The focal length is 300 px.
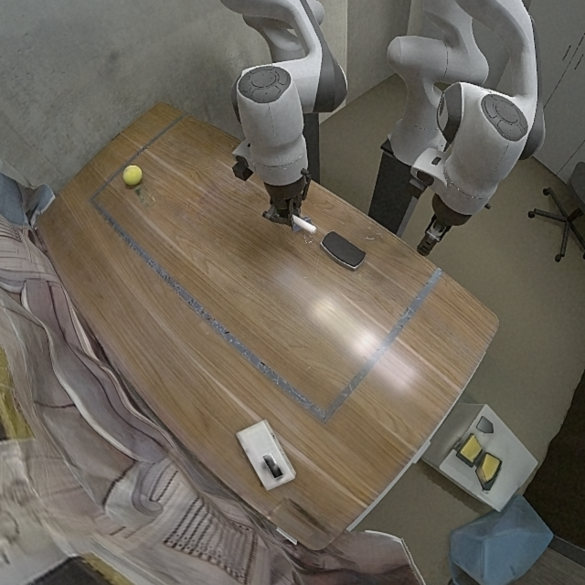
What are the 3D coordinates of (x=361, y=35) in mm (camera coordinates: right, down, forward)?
(485, -1809, 1566)

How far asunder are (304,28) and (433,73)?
0.35 metres

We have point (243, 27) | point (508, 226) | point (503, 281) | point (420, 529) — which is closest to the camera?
point (243, 27)

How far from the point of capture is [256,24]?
26.23 inches

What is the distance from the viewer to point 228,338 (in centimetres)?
69.7

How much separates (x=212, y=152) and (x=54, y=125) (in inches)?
25.17

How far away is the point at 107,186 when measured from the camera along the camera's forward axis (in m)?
0.90

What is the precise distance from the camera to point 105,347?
71.3 cm

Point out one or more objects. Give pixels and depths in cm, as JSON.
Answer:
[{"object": "white socket box", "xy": [276, 462], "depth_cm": 55.6}, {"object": "whiteboard eraser", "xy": [354, 261], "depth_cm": 70.3}]

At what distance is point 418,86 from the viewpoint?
0.56 m

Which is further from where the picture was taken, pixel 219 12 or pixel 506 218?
pixel 506 218

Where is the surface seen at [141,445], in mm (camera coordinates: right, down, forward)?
(-306, 310, 510)

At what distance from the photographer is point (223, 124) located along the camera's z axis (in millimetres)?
1411

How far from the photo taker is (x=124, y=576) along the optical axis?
186 millimetres

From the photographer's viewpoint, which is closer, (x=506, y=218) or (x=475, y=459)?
(x=475, y=459)

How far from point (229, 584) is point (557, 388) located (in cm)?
201.0

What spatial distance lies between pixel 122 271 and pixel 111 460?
0.54 meters

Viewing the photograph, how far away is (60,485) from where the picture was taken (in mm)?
255
